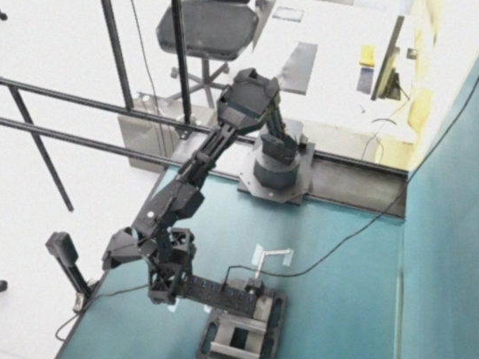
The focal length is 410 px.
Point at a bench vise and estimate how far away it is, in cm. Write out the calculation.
Location: (257, 327)
Opposite edges: (209, 311), (280, 331)
Apparent span = √((280 - 209)² + (331 - 311)²) = 74 px
True span ≈ 16.5 cm
Depth = focal length × true span / apparent span = 410 × 16.5 / 74 = 91.4 cm
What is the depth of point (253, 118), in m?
0.779
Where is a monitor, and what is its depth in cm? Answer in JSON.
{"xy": [384, 70], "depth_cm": 137.0}
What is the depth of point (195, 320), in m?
0.917
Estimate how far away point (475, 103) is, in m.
0.895
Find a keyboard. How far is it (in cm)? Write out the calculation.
Location: (296, 71)
Opposite edges: (281, 63), (312, 70)
Apparent span = √((312 - 281)² + (70 - 63)²) = 32 px
True span ≈ 12.4 cm
Depth = focal length × true span / apparent span = 410 × 12.4 / 32 = 158.9 cm
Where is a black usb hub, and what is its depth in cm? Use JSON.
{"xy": [237, 305], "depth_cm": 86.1}
